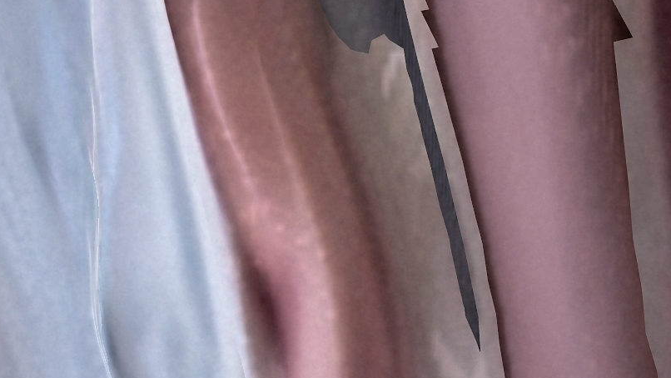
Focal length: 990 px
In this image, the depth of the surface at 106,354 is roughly 6.3in.
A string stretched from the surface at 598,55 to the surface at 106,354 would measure 4.0in.
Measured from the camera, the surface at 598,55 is 3.6in away.
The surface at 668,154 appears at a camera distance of 3.6in.
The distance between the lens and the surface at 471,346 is 4.4in.
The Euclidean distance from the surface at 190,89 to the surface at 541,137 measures 1.5in.
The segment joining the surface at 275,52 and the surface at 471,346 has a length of 1.6in.
